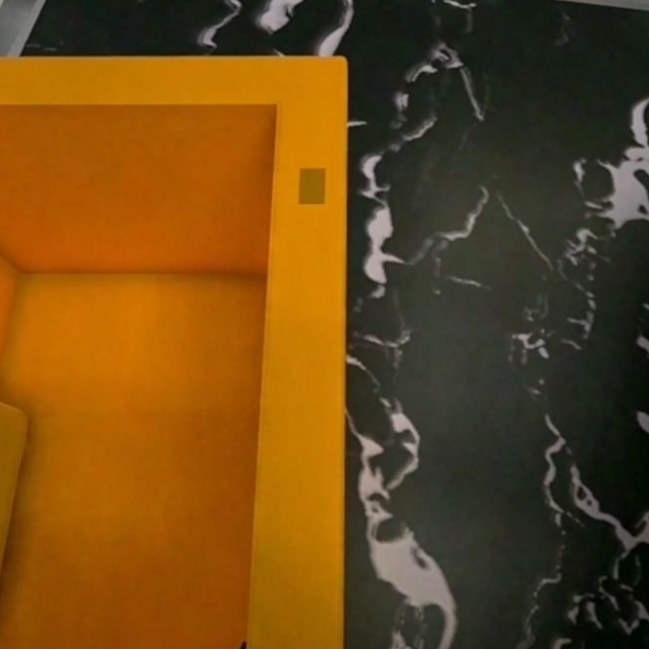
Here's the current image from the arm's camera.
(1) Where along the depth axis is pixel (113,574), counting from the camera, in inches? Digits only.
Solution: 6.3
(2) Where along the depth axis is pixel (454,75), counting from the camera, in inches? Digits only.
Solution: 9.2
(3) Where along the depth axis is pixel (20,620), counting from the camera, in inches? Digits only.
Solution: 6.2
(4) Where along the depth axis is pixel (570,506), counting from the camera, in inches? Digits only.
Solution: 6.6
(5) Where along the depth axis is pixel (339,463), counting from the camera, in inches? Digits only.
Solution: 3.7
